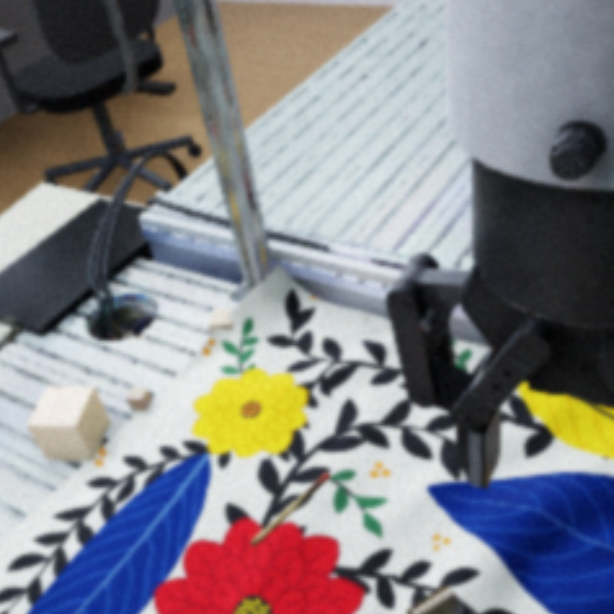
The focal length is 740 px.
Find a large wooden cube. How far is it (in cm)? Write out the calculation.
Pixel: (70, 424)
Edges: (26, 424), (110, 424)
Apparent size = 110 - 26 = 84 px
True size: about 9.3 cm
Distance = focal length * true size / apparent size = 740 * 9.3 / 84 = 81.9 cm
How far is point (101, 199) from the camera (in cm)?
121.3
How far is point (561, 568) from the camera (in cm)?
62.3
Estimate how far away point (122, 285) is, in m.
1.074
